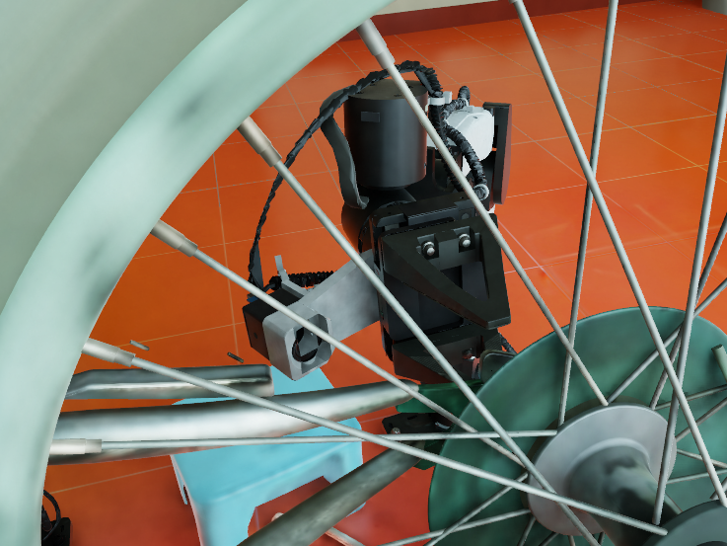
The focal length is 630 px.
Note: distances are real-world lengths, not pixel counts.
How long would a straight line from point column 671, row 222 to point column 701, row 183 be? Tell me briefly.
That's roughly 24.5 cm.
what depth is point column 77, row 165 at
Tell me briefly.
Close to 12.3 cm.
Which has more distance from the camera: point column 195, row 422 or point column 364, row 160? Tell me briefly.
Point column 364, row 160 is deeper.
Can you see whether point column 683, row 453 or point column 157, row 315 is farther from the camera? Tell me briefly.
I think point column 157, row 315.
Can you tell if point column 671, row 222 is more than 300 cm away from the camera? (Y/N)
N.
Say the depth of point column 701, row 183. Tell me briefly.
Around 155.2 cm.
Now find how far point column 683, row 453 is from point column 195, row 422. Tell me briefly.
Just about 19.2 cm.
